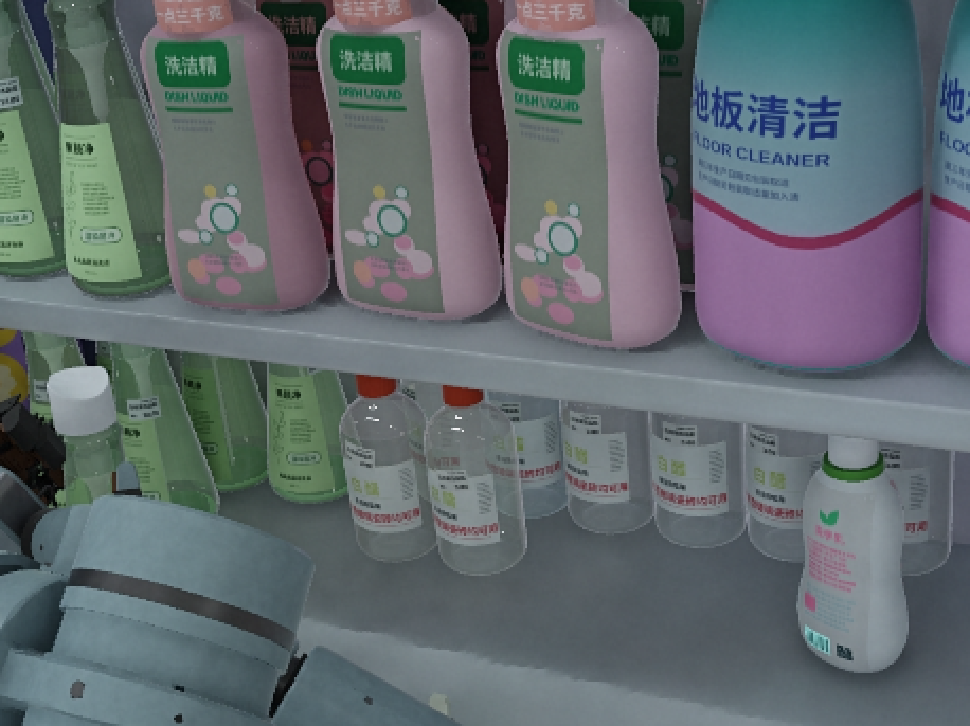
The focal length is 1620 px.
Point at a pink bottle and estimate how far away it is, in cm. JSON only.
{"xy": [259, 252], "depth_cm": 100.0}
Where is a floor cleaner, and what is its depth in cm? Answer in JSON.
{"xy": [848, 111], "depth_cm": 77.8}
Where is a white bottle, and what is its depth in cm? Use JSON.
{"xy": [860, 509], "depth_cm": 103.2}
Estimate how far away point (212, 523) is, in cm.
61.0
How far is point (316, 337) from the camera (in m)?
0.985
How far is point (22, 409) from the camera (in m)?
1.033
